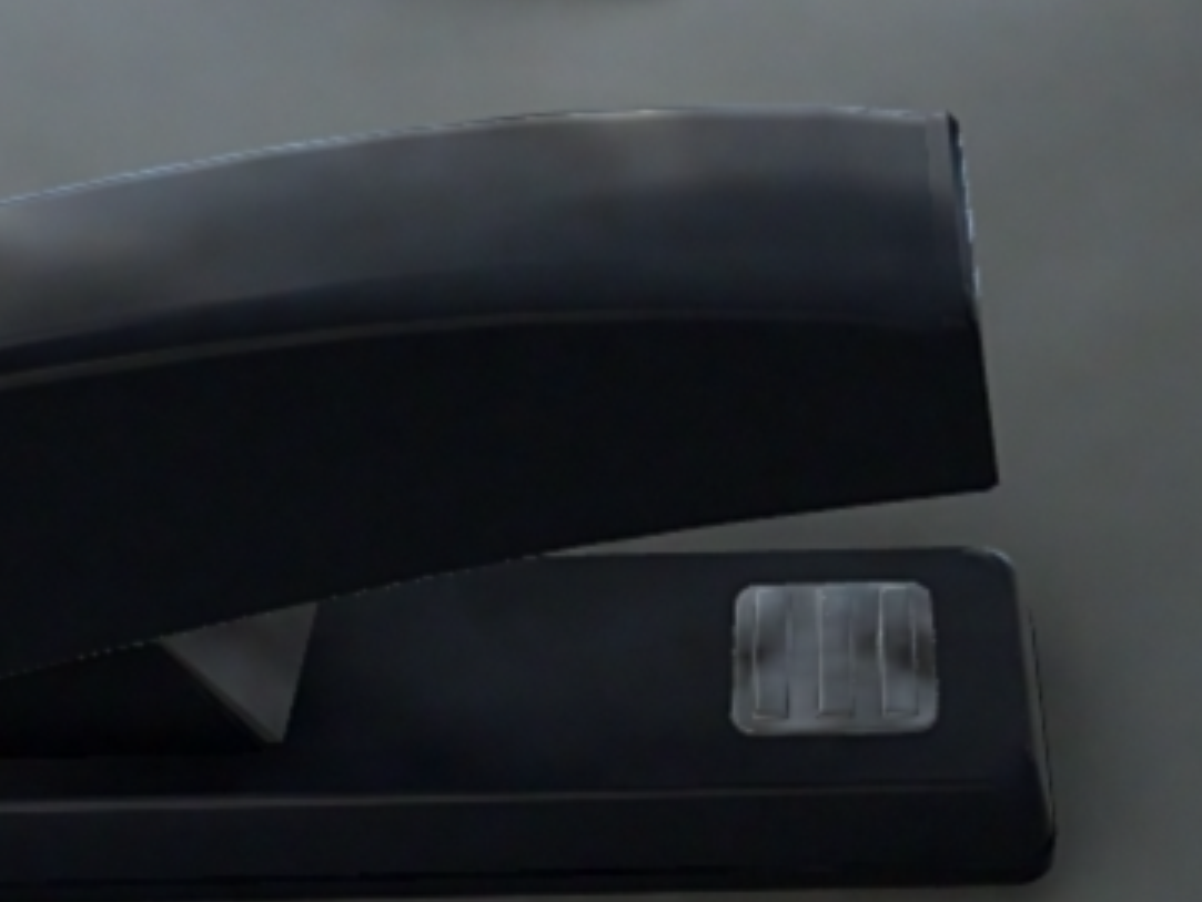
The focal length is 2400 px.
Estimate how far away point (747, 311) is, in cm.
15.7
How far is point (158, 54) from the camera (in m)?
0.299
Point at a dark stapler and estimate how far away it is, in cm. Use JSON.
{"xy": [331, 507], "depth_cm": 16.5}
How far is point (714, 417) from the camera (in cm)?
16.1
